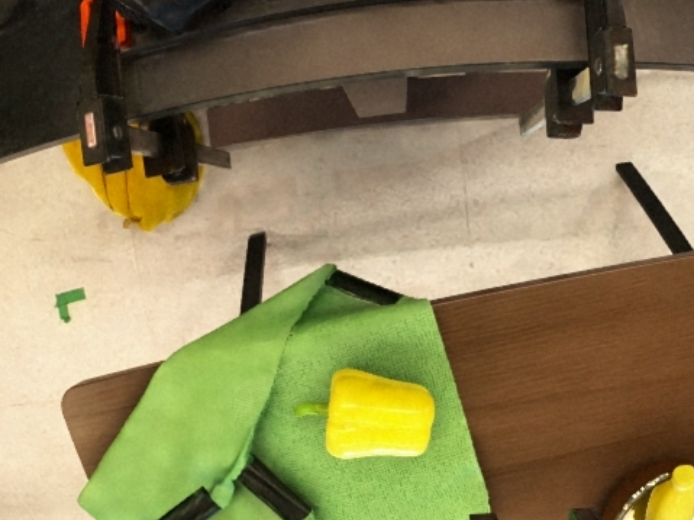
**Give me the range from the camera to the yellow pepper at (406, 414).**
around 28.9 cm

**Which has more distance from the camera: pixel (377, 288) or pixel (588, 310)?**
pixel (377, 288)

**Find the distance between pixel (667, 220) and the camera.**
around 82.5 cm

**Does pixel (559, 220) sit beyond the 70 cm mark from the camera?**
yes

